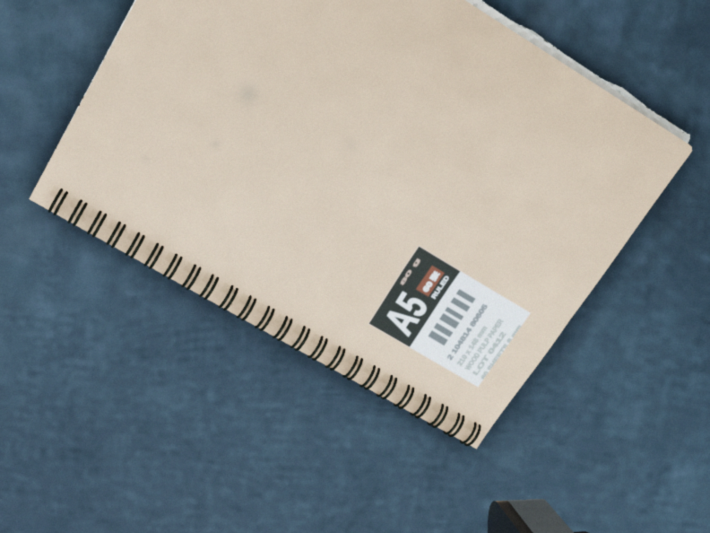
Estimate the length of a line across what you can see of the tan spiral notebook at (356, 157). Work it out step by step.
Physical span ≈ 21.3 cm
Edges: (121, 25), (592, 289)
Span in the image = √((592 − 121)² + (289 − 25)²) = 540 px
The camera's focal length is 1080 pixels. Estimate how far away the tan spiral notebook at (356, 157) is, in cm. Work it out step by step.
Distance from the camera = focal length × physical span ÷ span in the image = 1080 × 21.3 ÷ 540 = 42.6 cm
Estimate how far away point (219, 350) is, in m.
0.45
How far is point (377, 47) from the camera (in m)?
0.41
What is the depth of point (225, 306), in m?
0.44
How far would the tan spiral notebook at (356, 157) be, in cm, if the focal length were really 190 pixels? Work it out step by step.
Distance from the camera = focal length × physical span ÷ span in the image = 190 × 21.3 ÷ 540 = 7.5 cm
